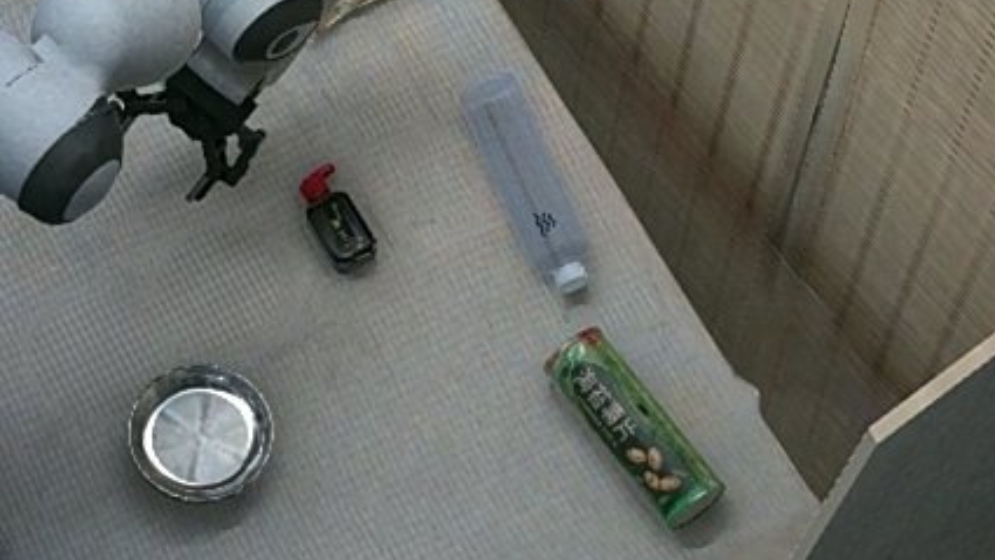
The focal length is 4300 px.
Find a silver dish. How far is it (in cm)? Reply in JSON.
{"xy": [216, 432], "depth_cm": 415.8}
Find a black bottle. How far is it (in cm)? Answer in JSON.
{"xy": [326, 214], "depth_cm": 427.4}
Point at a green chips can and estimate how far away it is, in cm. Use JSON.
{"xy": [621, 397], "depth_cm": 417.5}
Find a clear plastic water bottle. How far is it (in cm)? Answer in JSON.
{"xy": [506, 146], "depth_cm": 429.1}
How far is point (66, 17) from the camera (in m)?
3.645
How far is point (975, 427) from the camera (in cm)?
351.0
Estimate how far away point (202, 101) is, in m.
4.055
